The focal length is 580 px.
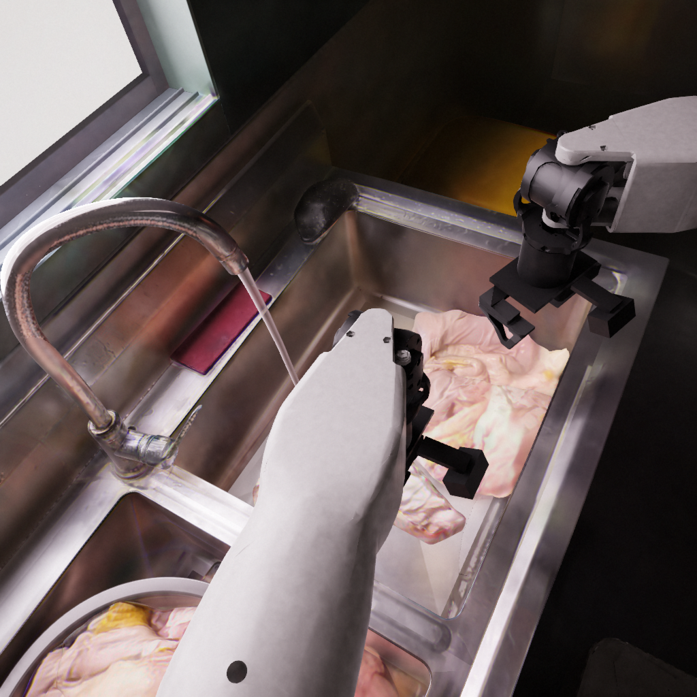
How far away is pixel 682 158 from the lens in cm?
49.0

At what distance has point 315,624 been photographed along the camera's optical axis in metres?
0.313

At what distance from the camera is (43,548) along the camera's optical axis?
0.680 metres

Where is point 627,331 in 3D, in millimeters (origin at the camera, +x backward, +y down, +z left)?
(-762, -22, -366)

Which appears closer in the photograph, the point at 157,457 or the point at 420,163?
the point at 157,457

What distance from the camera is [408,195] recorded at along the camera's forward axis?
37.67 inches

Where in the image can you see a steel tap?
(125, 457)

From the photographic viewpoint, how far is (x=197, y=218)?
46.6cm

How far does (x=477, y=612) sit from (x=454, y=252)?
53.3 cm

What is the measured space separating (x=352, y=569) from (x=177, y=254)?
552 mm

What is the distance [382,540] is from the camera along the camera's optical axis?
0.407m

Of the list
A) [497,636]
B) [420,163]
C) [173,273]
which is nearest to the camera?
[497,636]

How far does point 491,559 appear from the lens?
2.043 ft

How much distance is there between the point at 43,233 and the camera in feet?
1.444

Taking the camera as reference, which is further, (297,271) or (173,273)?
(297,271)

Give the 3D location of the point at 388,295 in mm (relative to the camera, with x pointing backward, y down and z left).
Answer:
(-1088, -100, -74)

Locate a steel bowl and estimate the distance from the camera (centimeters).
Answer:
[65,625], 64.8 centimeters

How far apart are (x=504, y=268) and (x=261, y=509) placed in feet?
1.358

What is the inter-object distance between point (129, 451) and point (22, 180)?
339 mm
